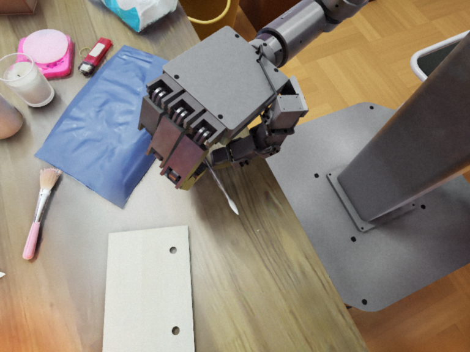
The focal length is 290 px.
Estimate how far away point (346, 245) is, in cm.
72.9
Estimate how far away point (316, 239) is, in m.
0.73
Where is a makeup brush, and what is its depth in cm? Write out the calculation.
Pixel: (48, 175)
Edge pixels: (22, 255), (52, 168)
Size in the image = √((52 − 22)² + (255 − 168)²) = 92 px
True size ≈ 11.8 cm
Depth = focal length × true size ÷ size in the image = 290 × 11.8 ÷ 92 = 37.2 cm
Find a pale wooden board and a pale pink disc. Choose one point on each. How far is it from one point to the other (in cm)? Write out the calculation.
Pale wooden board: at (134, 300), depth ≈ 35.6 cm
Pale pink disc: at (39, 47), depth ≈ 49.3 cm
Gap across the image ≈ 42.2 cm
Depth gap = 49.3 − 35.6 = 13.7 cm
Straight-line distance = √(gap across the image² + depth gap²) = √(42.2² + 13.7²) = 44.4 cm
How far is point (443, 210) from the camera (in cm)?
77.6
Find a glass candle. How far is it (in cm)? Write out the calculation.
Pixel: (28, 80)
Edge pixels: (13, 92), (38, 67)
Size in the image = √((38 − 13)² + (92 − 67)²) = 35 px
True size ≈ 5.1 cm
Depth = focal length × true size ÷ size in the image = 290 × 5.1 ÷ 35 = 42.3 cm
